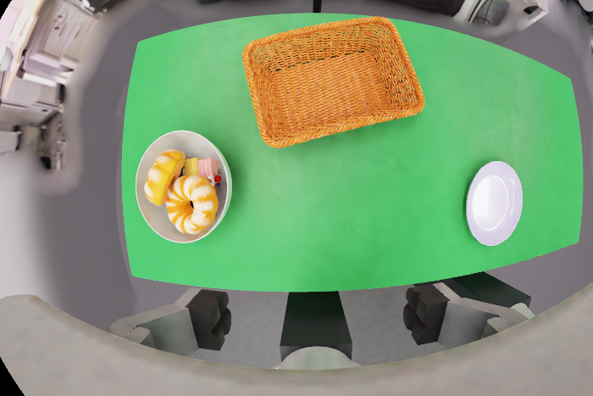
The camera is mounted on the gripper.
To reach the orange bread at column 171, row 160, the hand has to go left.
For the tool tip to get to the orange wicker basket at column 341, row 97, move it 2.6in to the right, 8.0in up and 15.5in forward.
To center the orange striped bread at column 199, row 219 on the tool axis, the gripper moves 7.4in to the left and 1.0in down.
